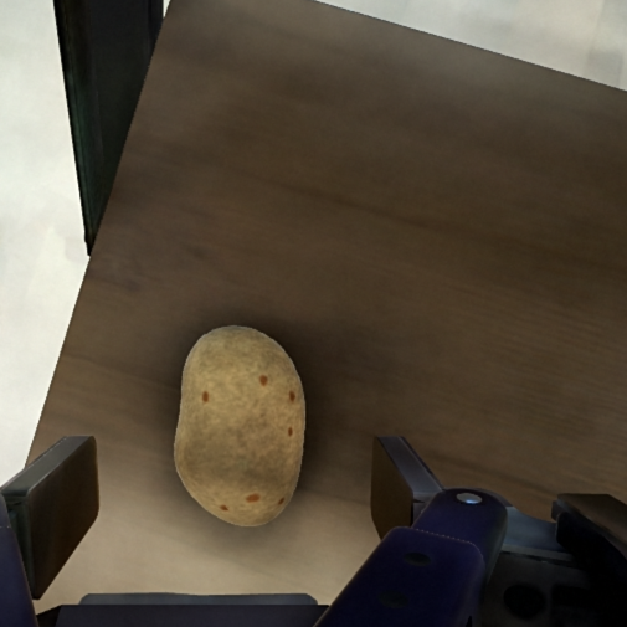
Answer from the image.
length of the beige potato at (261, 421): 2.2in
width of the beige potato at (261, 421) in scene: 1.5in
the beige potato at (261, 421) z-depth: 5.8in
